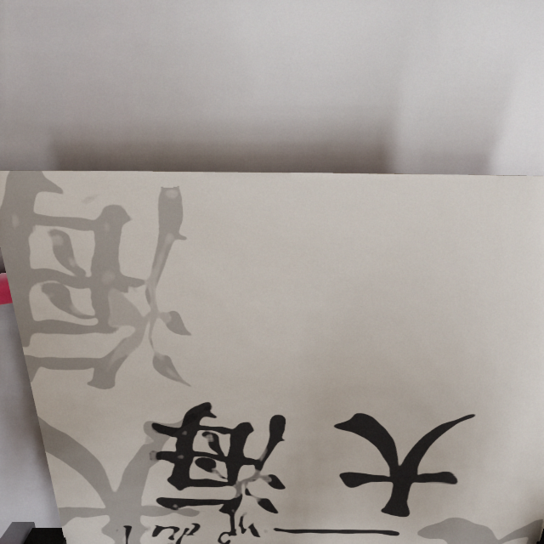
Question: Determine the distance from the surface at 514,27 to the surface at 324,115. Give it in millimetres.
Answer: 41 mm.

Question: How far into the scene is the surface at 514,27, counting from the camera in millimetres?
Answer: 96 mm.

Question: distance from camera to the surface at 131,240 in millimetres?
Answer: 72 mm.

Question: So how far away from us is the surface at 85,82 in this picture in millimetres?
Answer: 96 mm.

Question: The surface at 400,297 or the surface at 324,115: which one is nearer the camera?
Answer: The surface at 400,297.

